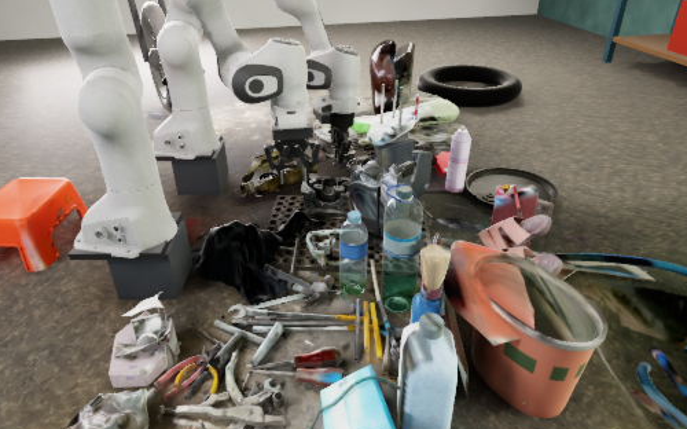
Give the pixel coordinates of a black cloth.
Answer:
(249, 252)

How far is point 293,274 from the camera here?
122.0cm

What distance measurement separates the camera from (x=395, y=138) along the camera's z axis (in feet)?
4.027

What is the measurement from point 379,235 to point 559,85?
1.697 m

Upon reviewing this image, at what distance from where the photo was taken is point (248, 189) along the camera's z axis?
1522 millimetres

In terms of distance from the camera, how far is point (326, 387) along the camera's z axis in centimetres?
91.8

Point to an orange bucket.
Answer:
(576, 330)

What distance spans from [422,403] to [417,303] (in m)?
0.172

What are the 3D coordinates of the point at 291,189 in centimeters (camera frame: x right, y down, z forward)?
(-17.0, -8.4, 159.0)

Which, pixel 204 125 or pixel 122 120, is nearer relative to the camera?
pixel 122 120

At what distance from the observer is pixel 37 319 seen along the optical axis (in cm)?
108.1

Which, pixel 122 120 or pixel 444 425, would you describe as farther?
pixel 122 120

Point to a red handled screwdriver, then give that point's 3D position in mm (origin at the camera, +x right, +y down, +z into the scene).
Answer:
(330,355), at (-26, 270, 951)

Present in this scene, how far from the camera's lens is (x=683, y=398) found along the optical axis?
0.990m

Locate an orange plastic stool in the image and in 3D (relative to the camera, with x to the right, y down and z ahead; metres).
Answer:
[44, 201], at (-0.784, -0.034, 1.249)

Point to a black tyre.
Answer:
(502, 95)

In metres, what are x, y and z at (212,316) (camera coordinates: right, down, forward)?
(-0.295, 0.229, 1.092)

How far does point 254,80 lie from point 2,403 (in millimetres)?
782

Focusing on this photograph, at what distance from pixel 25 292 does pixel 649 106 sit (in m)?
2.489

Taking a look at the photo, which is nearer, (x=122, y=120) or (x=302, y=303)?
(x=122, y=120)

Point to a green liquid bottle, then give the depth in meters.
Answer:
(403, 245), 0.996 meters

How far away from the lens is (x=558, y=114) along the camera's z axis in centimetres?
215.6

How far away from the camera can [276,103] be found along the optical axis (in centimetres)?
108.1
